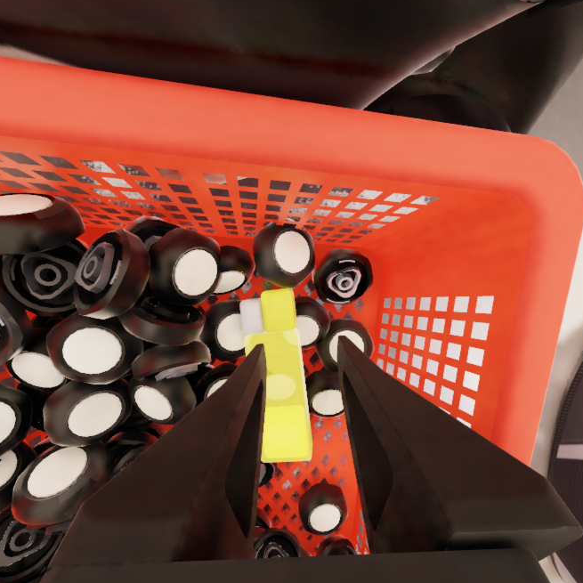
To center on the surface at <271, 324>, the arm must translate left.
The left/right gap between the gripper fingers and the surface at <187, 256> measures four centimetres to the left.
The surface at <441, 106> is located fourteen centimetres from the end effector's fingertips.
